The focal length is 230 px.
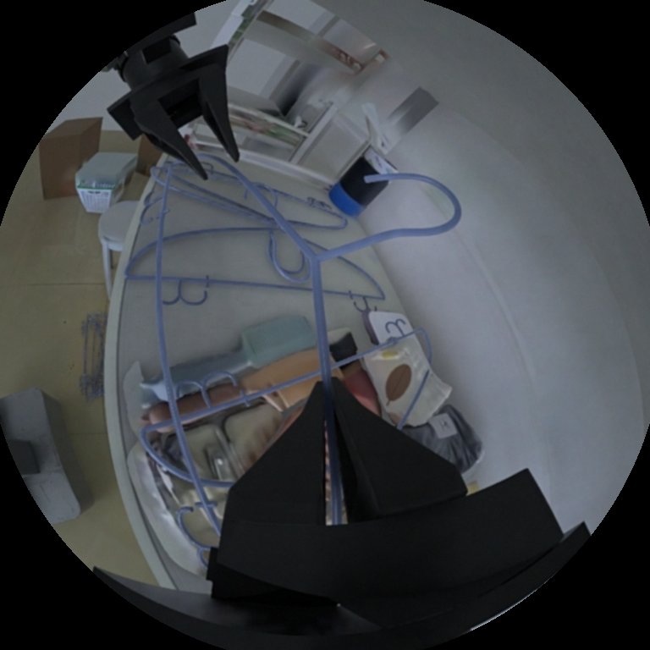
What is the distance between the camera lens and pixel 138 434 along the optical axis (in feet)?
0.424

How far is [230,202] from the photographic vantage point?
32.4 cm

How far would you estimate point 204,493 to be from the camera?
97 mm

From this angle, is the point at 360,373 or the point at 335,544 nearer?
the point at 335,544

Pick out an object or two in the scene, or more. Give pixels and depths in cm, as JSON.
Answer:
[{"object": "white plastic basket", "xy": [105, 180], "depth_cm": 78.8}, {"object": "blue hanger", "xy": [328, 417], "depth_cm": 10.4}]

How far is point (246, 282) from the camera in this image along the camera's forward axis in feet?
0.889

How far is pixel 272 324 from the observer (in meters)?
0.260

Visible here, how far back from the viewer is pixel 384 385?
0.297 m

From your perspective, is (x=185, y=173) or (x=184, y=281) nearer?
(x=184, y=281)

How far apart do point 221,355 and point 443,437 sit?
30.8 cm

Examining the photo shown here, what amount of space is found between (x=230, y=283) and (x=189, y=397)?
0.142 metres

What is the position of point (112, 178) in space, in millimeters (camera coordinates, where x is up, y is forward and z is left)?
(910, 809, 1314)

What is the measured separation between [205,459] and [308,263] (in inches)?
11.57

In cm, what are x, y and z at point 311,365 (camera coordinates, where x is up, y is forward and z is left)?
(-4.5, 25.8, 1.6)

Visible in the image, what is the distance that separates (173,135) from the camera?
0.100 metres

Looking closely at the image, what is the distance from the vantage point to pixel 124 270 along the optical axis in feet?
0.586

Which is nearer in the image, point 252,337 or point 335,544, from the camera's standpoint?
point 335,544

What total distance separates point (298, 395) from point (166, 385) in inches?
5.53
